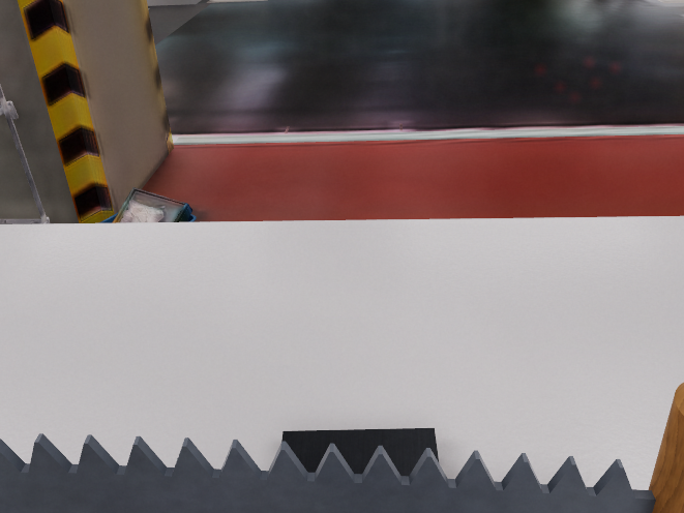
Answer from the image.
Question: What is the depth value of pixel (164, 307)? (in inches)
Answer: Depth: 14.6 inches.

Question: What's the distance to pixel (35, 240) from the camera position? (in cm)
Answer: That's 44.5 centimeters.

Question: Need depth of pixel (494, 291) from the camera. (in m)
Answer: Close to 0.371 meters.

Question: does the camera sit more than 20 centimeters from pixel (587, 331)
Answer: Yes.

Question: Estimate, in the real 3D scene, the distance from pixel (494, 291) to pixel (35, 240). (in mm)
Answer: It's about 297 millimeters.

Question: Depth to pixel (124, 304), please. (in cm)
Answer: Around 37.5 centimeters.

